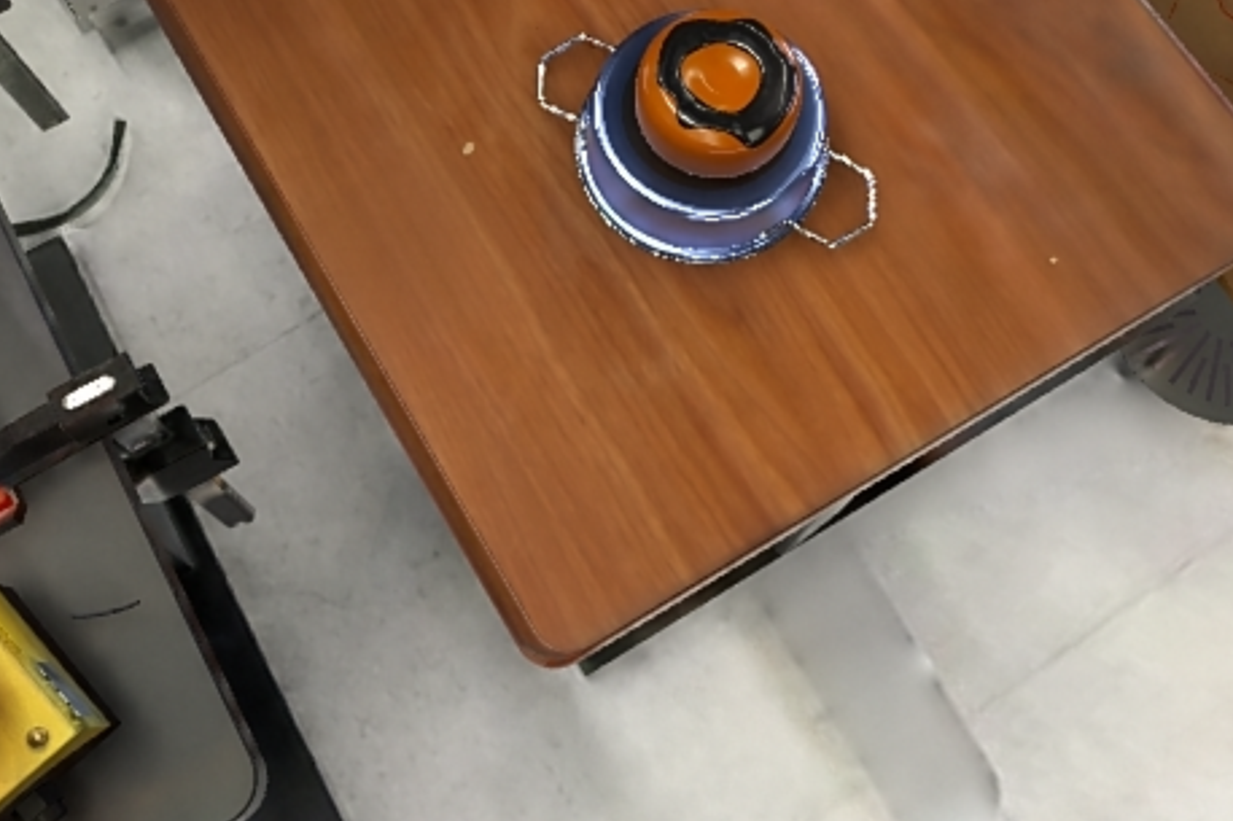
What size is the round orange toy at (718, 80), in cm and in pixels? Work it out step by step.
True size ≈ 6.0 cm
Endpoints: (718, 10), (718, 176)
Size in pixels = 176 - 10 = 166 px
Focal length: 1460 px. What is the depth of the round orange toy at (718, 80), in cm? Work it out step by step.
Distance from the camera = focal length * true size / size in pixels = 1460 * 6.0 / 166 = 52.8 cm
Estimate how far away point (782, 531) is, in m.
0.530
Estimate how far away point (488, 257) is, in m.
0.564
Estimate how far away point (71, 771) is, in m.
0.553
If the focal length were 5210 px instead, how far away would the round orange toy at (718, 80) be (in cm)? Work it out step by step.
Distance from the camera = focal length * true size / size in pixels = 5210 * 6.0 / 166 = 188.3 cm
